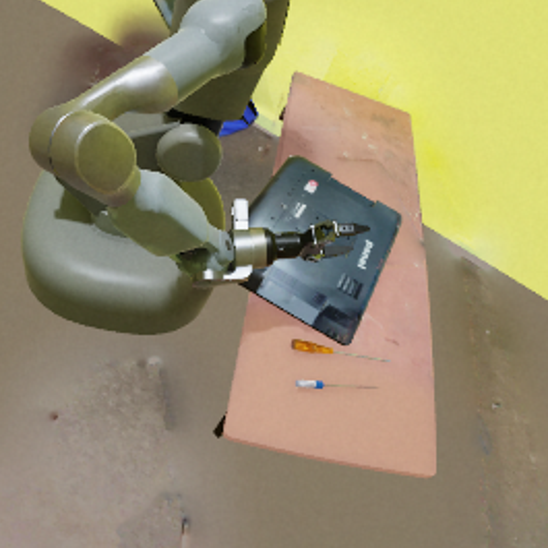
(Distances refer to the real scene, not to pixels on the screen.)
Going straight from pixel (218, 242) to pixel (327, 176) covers 1.9 ft.
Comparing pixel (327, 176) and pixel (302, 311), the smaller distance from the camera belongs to pixel (302, 311).
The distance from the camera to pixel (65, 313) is 4.6 ft.
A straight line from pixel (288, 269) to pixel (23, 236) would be 2.3 ft long.
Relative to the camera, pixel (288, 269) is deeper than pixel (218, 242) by 0.8 ft.
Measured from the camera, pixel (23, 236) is 4.4 ft away.
